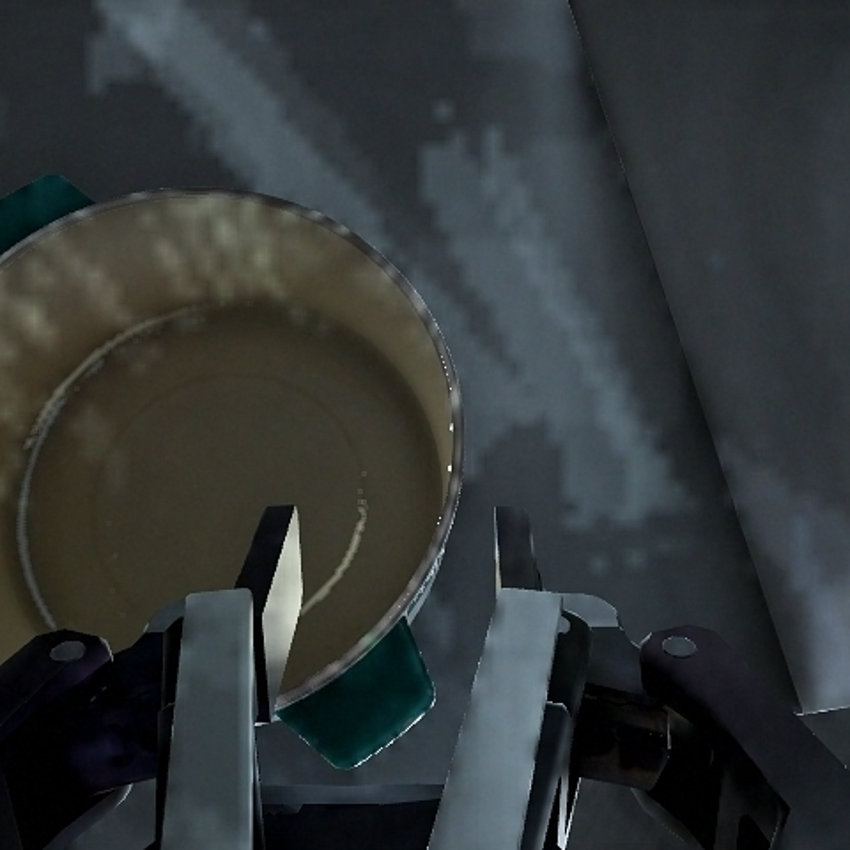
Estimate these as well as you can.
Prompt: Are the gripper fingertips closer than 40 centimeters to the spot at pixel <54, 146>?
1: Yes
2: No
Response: 1

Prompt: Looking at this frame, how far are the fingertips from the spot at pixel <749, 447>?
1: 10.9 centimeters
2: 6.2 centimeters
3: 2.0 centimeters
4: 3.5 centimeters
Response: 1

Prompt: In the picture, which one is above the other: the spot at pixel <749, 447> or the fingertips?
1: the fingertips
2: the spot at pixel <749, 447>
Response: 2

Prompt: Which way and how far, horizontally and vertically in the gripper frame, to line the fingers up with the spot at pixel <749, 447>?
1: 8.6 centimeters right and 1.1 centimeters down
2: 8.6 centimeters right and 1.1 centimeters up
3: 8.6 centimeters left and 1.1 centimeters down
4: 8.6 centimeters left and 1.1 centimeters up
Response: 1

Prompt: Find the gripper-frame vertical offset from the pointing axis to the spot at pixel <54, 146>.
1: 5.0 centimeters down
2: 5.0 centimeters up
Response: 2

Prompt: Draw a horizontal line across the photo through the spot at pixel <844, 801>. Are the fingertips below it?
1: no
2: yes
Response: 1

